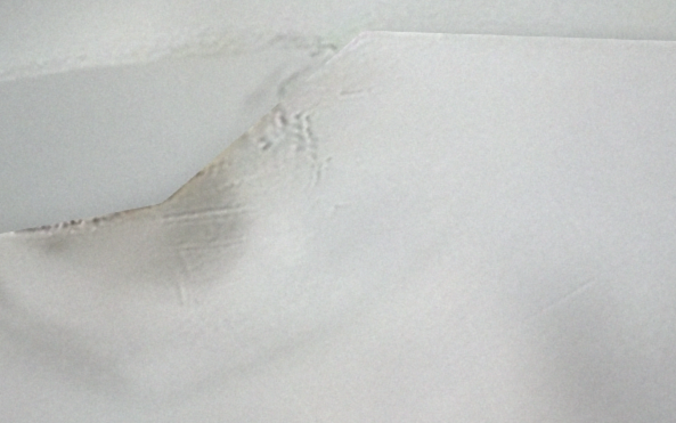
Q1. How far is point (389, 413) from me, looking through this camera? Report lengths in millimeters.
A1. 547

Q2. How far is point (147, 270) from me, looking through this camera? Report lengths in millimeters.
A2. 551

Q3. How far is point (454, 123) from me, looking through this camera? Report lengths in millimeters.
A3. 559

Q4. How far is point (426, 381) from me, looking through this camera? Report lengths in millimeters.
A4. 549

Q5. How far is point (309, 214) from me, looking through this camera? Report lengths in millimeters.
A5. 554

